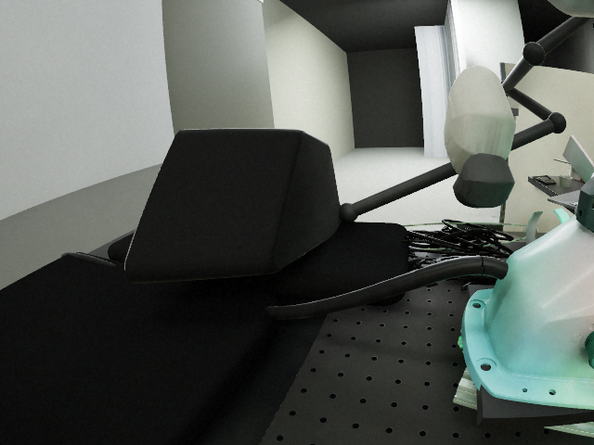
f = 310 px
Q: What is the range offset of the spot at pixel (240, 366) behind the spot at pixel (440, 438)?
A: 0.086m
Q: Out of the spot at pixel (349, 260) and the spot at pixel (225, 179), which is closer in?
A: The spot at pixel (225, 179)
Q: Depth reading at the spot at pixel (173, 301)?
A: 0.341m
Q: Which of the spot at pixel (251, 421) and the spot at pixel (347, 223) is at the front, depth-wise?
A: The spot at pixel (251, 421)
